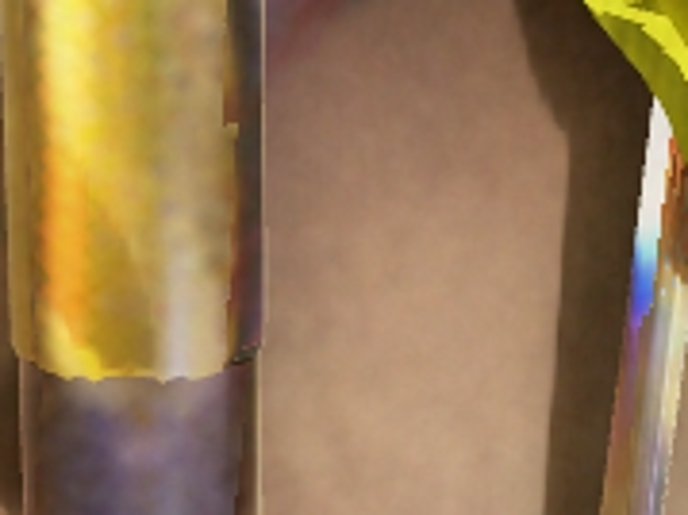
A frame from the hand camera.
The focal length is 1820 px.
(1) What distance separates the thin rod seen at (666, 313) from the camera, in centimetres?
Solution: 14.3cm
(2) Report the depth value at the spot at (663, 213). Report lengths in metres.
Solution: 0.142m
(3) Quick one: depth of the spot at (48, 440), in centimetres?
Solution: 12.9cm
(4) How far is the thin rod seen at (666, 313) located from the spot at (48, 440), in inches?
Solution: 1.9in
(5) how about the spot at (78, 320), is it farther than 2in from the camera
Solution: yep
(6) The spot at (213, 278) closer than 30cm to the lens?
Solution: yep
